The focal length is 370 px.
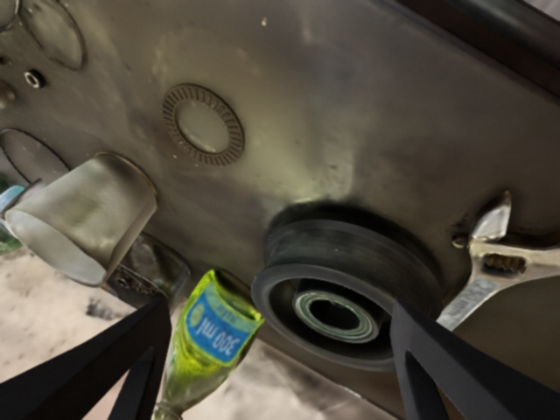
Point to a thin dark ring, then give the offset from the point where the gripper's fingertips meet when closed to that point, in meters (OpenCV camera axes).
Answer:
[80,43], offset (-0.134, -0.145, 0.135)

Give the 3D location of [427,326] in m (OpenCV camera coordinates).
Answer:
(0.036, 0.028, 0.091)

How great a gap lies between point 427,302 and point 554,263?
0.078 meters

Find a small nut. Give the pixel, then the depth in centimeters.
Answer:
(36, 79), 29.0 centimeters

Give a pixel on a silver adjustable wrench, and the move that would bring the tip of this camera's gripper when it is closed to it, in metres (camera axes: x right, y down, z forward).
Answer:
(485, 275), offset (0.130, 0.009, 0.120)

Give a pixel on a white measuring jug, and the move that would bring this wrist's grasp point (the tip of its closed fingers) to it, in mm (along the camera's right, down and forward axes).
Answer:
(98, 226), offset (-139, -20, 169)

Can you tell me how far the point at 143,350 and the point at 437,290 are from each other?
0.217 meters

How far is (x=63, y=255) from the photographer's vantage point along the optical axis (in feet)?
1.113

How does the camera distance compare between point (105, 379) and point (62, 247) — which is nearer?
point (105, 379)

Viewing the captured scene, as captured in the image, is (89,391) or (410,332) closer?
(89,391)

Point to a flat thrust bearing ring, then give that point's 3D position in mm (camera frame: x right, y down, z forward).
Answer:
(198, 92), at (-52, -76, 239)

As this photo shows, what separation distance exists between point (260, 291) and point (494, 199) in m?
0.170

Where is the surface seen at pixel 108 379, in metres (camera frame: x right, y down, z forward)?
(-0.037, 0.036, 0.080)

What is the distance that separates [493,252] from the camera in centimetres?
22.2

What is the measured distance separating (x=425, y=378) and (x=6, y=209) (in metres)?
0.364

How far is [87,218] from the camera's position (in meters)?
0.282

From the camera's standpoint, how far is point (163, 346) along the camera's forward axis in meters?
0.111

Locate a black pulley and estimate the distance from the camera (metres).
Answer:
(365, 266), 0.236 metres

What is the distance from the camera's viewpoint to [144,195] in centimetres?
32.7

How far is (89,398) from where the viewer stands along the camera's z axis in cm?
7.3

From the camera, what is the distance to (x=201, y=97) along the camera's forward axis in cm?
24.0

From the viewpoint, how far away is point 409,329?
0.099 m

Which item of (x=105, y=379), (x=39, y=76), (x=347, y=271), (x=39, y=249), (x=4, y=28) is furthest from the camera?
(x=39, y=249)
